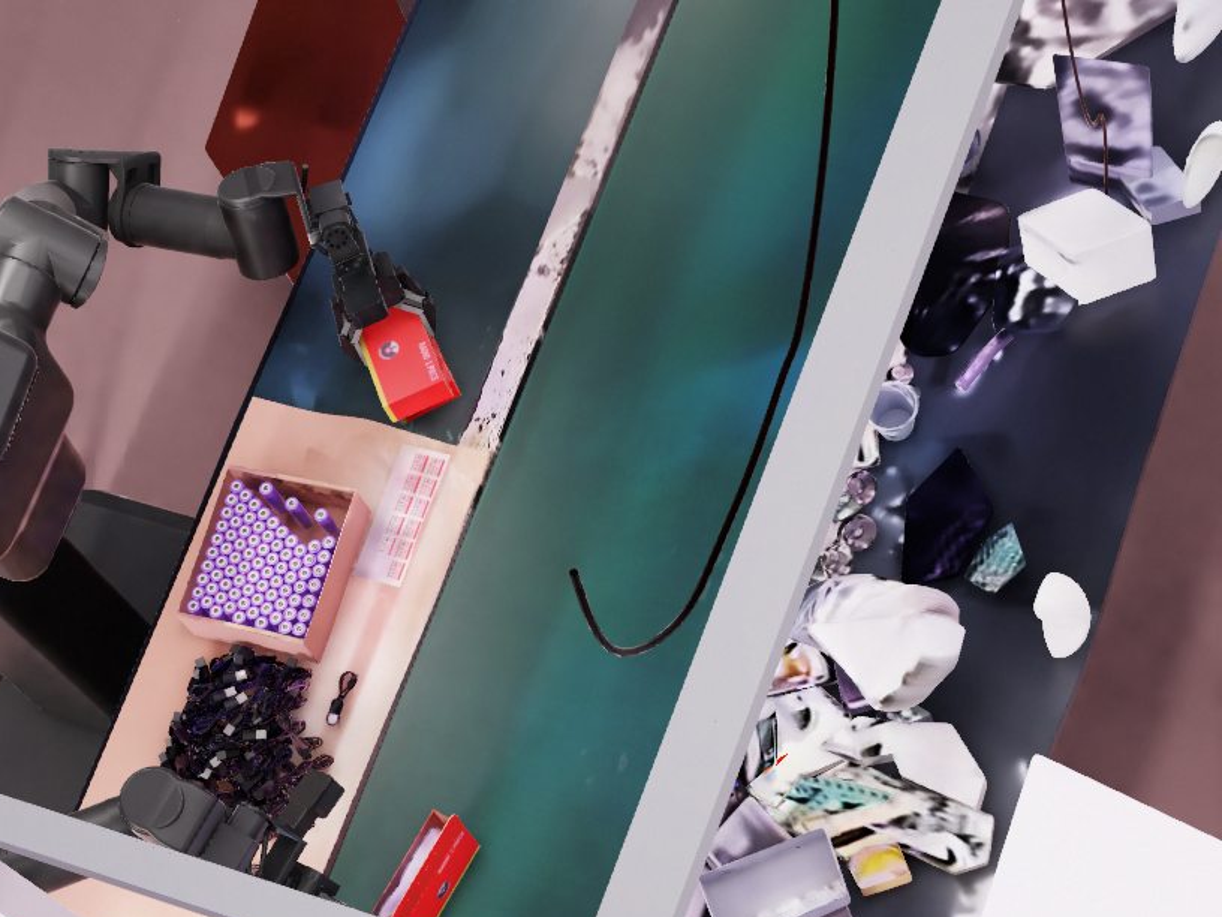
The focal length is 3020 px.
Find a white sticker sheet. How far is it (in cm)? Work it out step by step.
Position in the image: (420, 469)
Edges: (376, 581), (426, 449)
Apparent span = √((426 − 376)² + (581 − 449)²) = 141 px
Physical span ≈ 18.4 cm
Distance from the camera = focal length × physical span ÷ apparent span = 3020 × 18.4 ÷ 141 = 394.1 cm
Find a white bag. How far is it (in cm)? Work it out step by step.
Position in the image: (864, 634)
Edges: (844, 671), (916, 584)
Apparent span = √((916 − 844)² + (671 − 584)²) = 113 px
Physical span ≈ 13.1 cm
Distance from the camera = focal length × physical span ÷ apparent span = 3020 × 13.1 ÷ 113 = 350.1 cm
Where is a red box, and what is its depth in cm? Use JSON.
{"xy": [423, 895], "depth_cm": 356.1}
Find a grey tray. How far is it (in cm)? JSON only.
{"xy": [780, 887], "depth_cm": 346.6}
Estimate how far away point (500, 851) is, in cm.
364.1
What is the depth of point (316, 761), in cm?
371.9
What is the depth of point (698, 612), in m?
3.674
